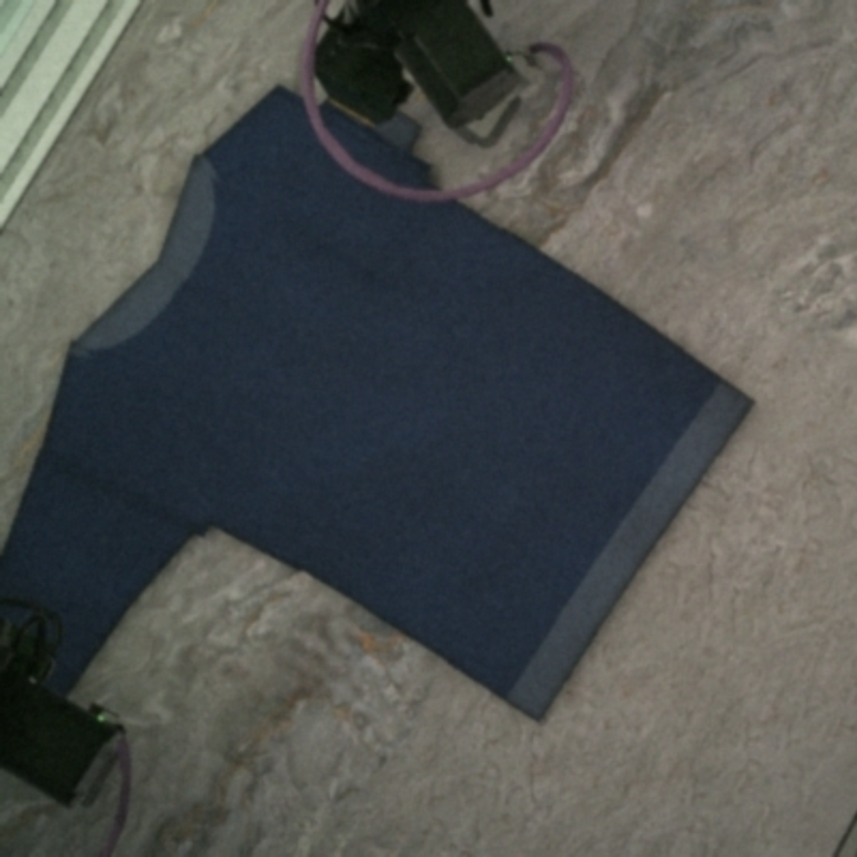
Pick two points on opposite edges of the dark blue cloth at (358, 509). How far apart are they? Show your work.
True size ≈ 40.3 cm
Opposite edges: (86, 327), (580, 659)
Apparent size = √((580 - 86)² + (659 - 327)²) = 595 px
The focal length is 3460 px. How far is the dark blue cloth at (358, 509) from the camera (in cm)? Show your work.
Distance from the camera = focal length × true size / apparent size = 3460 × 40.3 / 595 = 234.3 cm
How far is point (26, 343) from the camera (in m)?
2.339
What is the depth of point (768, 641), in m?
2.366
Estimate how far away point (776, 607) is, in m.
2.369
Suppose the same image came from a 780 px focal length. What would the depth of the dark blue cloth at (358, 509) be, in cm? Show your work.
Distance from the camera = focal length × true size / apparent size = 780 × 40.3 / 595 = 52.8 cm
